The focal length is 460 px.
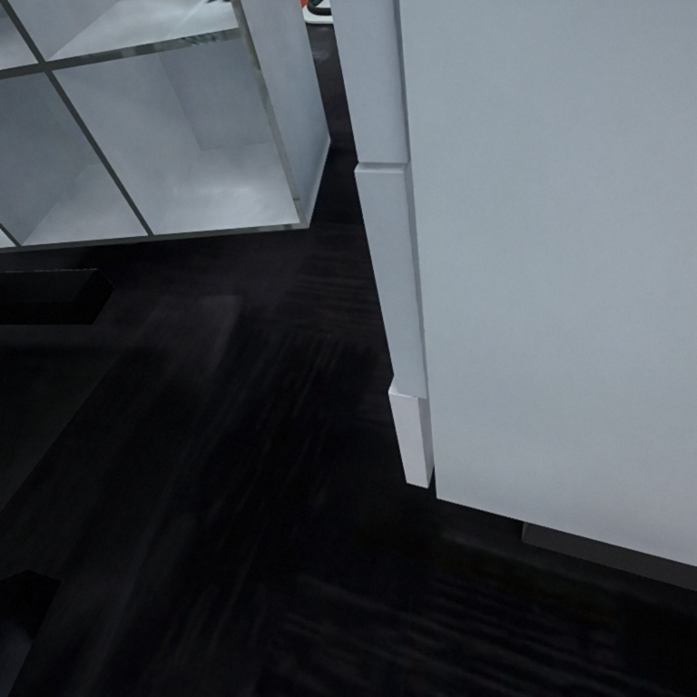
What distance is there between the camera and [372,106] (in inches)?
5.66

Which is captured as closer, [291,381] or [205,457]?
[205,457]

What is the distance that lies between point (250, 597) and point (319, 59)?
4.409 feet

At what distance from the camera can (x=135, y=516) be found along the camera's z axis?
0.533 meters

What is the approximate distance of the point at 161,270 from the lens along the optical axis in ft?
2.676

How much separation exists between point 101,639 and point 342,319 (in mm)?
456

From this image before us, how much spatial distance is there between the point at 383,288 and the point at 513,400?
0.089m

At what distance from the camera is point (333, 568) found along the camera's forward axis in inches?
18.15

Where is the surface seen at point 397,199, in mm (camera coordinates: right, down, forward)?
(18, -54, 166)

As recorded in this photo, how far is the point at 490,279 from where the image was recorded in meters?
0.175

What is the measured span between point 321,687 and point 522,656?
17.4 cm

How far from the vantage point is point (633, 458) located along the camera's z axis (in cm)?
23.6

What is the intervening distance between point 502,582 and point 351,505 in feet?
0.532

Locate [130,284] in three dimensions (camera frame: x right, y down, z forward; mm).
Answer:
(-381, -112, 808)

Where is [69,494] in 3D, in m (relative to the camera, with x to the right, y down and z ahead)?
(-0.343, 0.179, 0.568)

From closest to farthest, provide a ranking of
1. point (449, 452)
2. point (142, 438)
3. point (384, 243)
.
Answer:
point (384, 243) < point (449, 452) < point (142, 438)

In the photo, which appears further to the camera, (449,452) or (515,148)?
(449,452)

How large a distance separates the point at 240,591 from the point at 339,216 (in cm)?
60.5

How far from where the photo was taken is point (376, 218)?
0.578 ft

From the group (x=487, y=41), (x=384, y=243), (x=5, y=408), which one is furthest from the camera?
(x=5, y=408)

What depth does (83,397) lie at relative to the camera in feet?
2.177

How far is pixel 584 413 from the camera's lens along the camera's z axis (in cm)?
22.1

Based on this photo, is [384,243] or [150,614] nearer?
[384,243]
